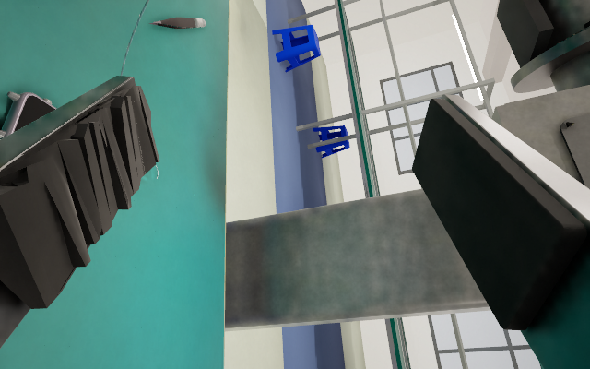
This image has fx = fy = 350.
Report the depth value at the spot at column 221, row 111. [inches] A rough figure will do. 19 inches
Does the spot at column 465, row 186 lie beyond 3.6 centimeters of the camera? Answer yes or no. Yes
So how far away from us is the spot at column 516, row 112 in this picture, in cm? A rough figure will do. 44 centimeters
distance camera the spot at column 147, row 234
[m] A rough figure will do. 0.29 meters
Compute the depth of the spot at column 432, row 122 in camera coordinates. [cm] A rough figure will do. 8 centimeters
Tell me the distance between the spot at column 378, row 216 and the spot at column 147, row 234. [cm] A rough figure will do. 28 centimeters
